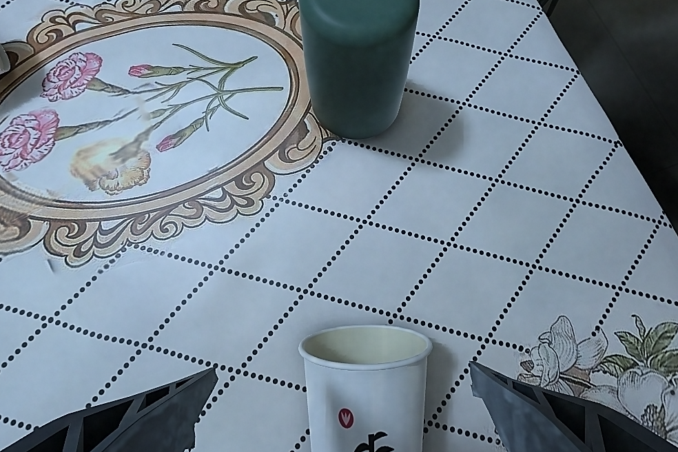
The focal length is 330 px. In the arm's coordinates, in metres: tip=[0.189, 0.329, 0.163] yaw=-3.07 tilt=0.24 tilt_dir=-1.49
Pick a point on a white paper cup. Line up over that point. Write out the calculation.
White paper cup: at (348, 439)
Spot straight below the gripper: (347, 335)
Offset right in the picture ≈ 0.000 m
Offset up in the picture ≈ -0.035 m
Picture right, in the arm's axes = (cos(yaw), sin(yaw)) = (cos(-3.07), sin(-3.07)) = (-0.997, -0.072)
Picture up, in the arm's axes = (-sin(yaw), cos(yaw)) = (0.072, -0.997)
Move = offset right * picture right + offset up * picture up = 0.000 * (-0.997, -0.072) + (-0.035) * (0.072, -0.997) = (-0.003, 0.035) m
Goal = tip + move = (0.189, 0.329) + (-0.003, 0.035) = (0.186, 0.364) m
Distance to move = sqrt((-0.003)^2 + 0.035^2) = 0.035 m
Lined up before the move (within 0.02 m)? 0.035 >= 0.02, so no
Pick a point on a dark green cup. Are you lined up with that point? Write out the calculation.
Dark green cup: at (341, 37)
Spot straight below the gripper: (347, 335)
Offset right in the picture ≈ -0.003 m
Offset up in the picture ≈ 0.149 m
Picture right, in the arm's axes = (cos(yaw), sin(yaw)) = (cos(-3.07), sin(-3.07)) = (-0.997, -0.072)
Picture up, in the arm's axes = (-sin(yaw), cos(yaw)) = (0.072, -0.997)
Move = offset right * picture right + offset up * picture up = -0.003 * (-0.997, -0.072) + 0.149 * (0.072, -0.997) = (0.014, -0.148) m
Goal = tip + move = (0.189, 0.329) + (0.014, -0.148) = (0.203, 0.181) m
Distance to move = sqrt(0.014^2 + (-0.148)^2) = 0.149 m
Lined up (within 0.02 m)? 0.149 >= 0.02, so no
